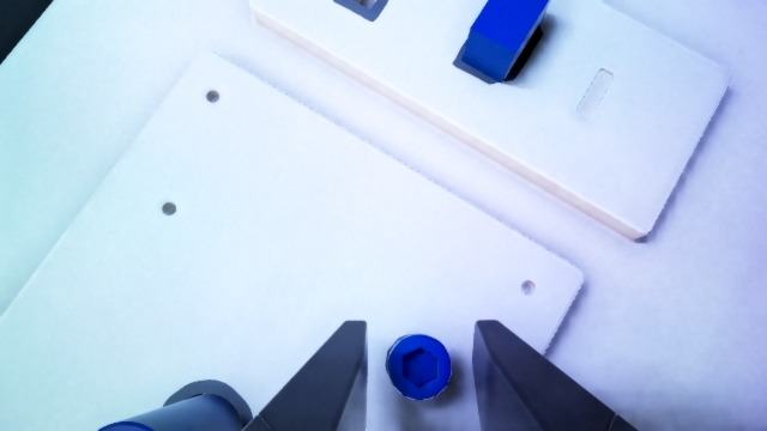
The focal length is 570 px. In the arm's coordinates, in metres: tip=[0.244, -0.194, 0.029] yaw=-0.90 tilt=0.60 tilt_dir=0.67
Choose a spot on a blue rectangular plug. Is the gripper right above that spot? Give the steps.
Blue rectangular plug: pixel (506, 37)
Spot straight below the gripper: (419, 344)
Gap right in the picture ≈ 0.021 m
Gap up in the picture ≈ 0.068 m
Picture right, in the arm's axes = (cos(yaw), sin(yaw)) = (cos(-0.90), sin(-0.90)) = (0.622, -0.783)
Picture up, in the arm's axes = (-sin(yaw), cos(yaw)) = (0.783, 0.622)
Move = gap right * picture right + gap up * picture up = 0.021 * (0.622, -0.783) + 0.068 * (0.783, 0.622) = (0.066, 0.026) m
Target = tip + move = (0.244, -0.194) + (0.066, 0.026) = (0.310, -0.168) m
Distance to move = sqrt(0.066^2 + 0.026^2) = 0.071 m
Lined up (within 0.02 m)? 0.071 >= 0.02, so no
